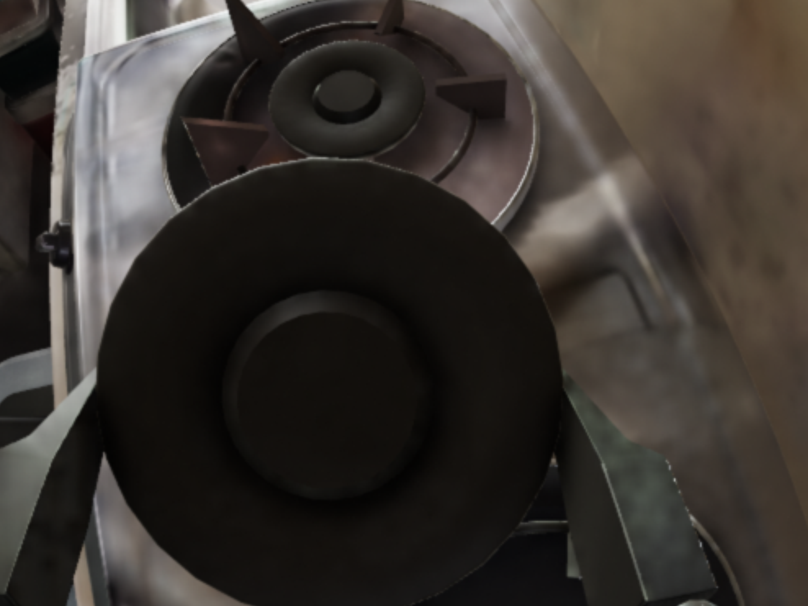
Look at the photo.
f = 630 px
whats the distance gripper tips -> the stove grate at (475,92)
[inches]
9.4 inches
